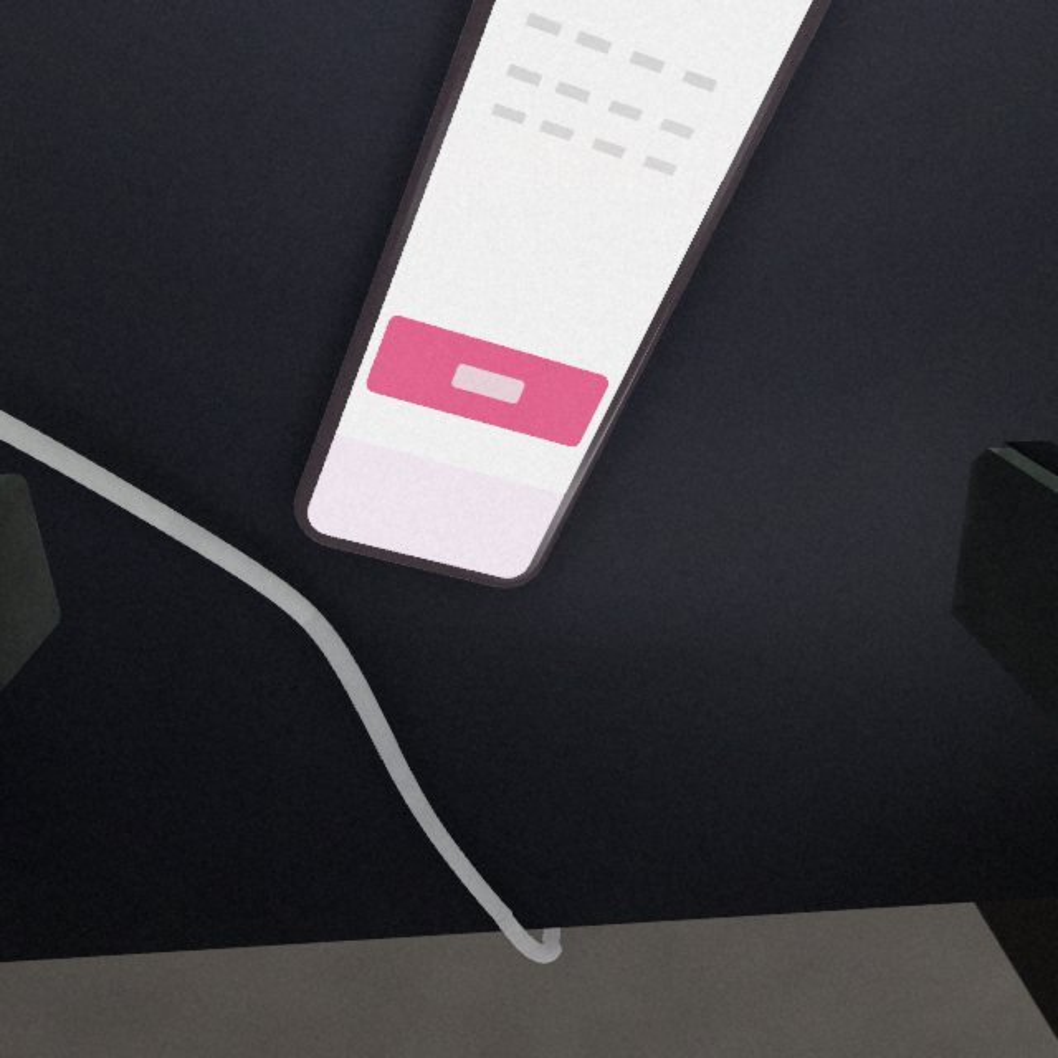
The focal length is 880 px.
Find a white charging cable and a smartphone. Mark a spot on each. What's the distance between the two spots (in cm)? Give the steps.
White charging cable: at (435, 832), depth ≈ 22.7 cm
Smartphone: at (501, 405), depth ≈ 18.1 cm
Offset across the image ≈ 10.5 cm
Depth offset = 22.7 − 18.1 = 4.6 cm
Total distance = √(offset across the image² + depth offset²) = √(10.5² + 4.6²) = 11.5 cm
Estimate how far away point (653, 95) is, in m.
0.157
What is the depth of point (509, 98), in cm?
15.6
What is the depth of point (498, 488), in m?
0.189
